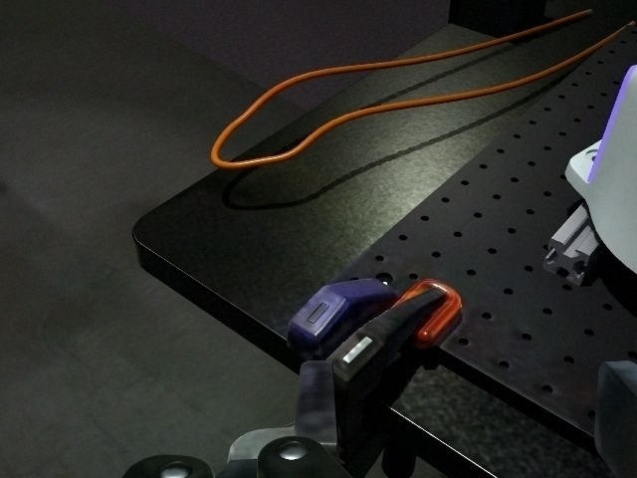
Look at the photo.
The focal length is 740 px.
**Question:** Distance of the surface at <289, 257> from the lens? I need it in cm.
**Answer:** About 48.1 centimeters.

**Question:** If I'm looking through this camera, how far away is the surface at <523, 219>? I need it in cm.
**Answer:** About 48.9 centimeters.

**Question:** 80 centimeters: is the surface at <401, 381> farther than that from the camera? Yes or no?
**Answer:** No.

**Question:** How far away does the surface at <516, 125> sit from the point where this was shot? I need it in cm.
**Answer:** About 57.4 centimeters.

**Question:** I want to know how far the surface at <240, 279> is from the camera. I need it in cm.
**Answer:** About 46.6 centimeters.

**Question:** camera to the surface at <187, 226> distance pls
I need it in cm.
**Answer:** About 50.4 centimeters.

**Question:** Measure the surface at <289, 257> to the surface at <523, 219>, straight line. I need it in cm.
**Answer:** About 15.7 centimeters.

